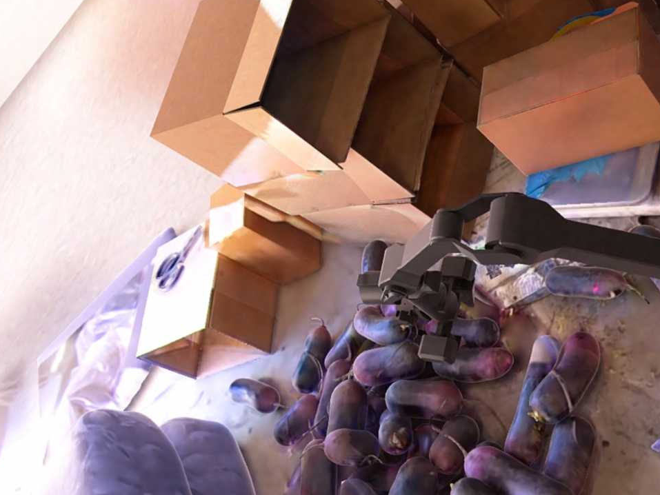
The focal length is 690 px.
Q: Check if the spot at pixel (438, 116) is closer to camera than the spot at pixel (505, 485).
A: No.
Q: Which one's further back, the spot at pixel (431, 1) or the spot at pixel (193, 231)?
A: spot at pixel (193, 231)
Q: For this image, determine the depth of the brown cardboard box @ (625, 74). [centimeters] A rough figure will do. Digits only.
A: 99
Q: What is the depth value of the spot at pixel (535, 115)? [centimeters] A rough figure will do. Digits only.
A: 110
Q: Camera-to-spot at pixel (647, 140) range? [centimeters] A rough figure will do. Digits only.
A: 111
